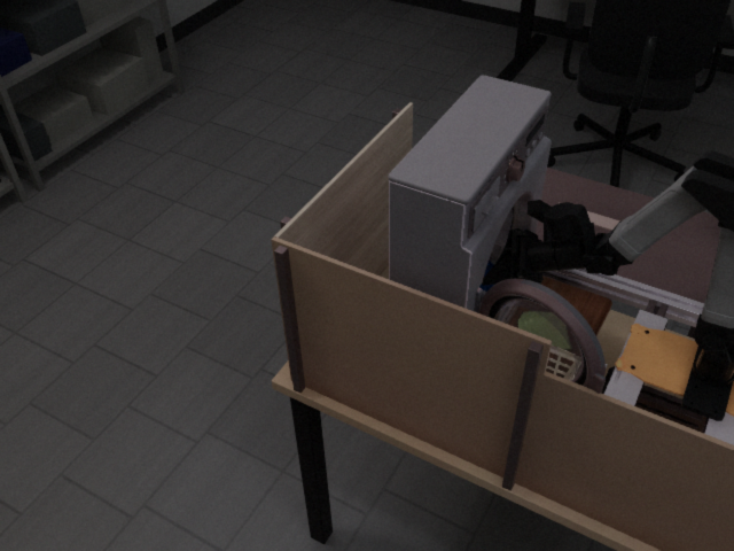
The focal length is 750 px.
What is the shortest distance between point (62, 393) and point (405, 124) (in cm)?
162.0

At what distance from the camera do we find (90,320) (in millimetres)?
2841

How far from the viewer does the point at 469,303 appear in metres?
1.291

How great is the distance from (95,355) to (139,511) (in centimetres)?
69.2

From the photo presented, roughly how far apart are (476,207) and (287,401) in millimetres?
1536

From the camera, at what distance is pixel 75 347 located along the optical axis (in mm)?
2744

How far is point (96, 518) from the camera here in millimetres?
2240

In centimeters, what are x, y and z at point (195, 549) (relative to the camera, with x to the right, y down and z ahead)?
(-49.7, 79.3, 216.2)

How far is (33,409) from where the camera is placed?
8.338ft

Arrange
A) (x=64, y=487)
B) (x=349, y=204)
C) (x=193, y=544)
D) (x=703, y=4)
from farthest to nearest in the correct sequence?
(x=703, y=4) → (x=64, y=487) → (x=193, y=544) → (x=349, y=204)

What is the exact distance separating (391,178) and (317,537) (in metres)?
1.340

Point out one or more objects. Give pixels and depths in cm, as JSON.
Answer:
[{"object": "washing machine soap drawer", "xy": [489, 204], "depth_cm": 121.3}]

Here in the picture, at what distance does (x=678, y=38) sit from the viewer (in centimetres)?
280.9

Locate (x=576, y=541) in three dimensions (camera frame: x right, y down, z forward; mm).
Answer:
(605, 767, 2155)

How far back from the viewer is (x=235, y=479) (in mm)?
2327

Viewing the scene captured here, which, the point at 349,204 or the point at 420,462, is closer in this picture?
the point at 349,204

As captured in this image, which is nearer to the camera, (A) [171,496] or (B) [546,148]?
(B) [546,148]

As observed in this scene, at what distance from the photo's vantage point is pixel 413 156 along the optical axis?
4.033 ft
